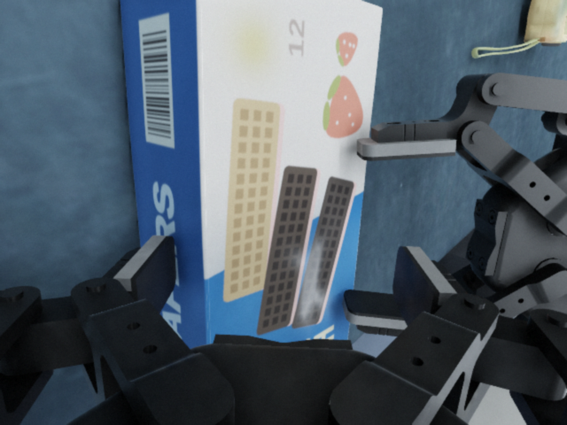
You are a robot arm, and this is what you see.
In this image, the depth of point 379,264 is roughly thirty-four centimetres.
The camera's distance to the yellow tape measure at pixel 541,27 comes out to forty-one centimetres.
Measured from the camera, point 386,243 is thirty-four centimetres away.
